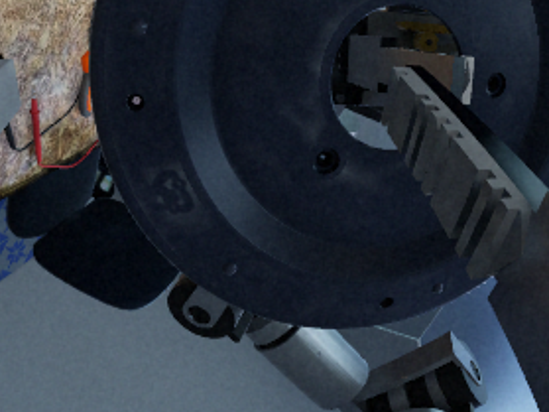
Question: How far does the spot at pixel column 12, row 190 lie from the point of view of this shot? I need it in millimeters. Return JSON.
Answer: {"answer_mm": 446}

Question: Judge whether the spot at pixel column 396, row 263 lies more than 260 mm away from the camera. Return JSON.
Answer: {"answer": false}

Question: Say how much deeper the spot at pixel column 455, row 377 sits than the spot at pixel column 329, row 280. I need it in millimeters. Return JSON.
Answer: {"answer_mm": 344}

Question: Quick one: the spot at pixel column 75, row 34 or the spot at pixel column 160, row 274, which is farther out from the camera? Return JSON.
Answer: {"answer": "spot at pixel column 160, row 274"}

Question: Depth estimate for the spot at pixel column 463, row 353, please. I need it in millimeters. Return JSON.
Answer: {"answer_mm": 486}

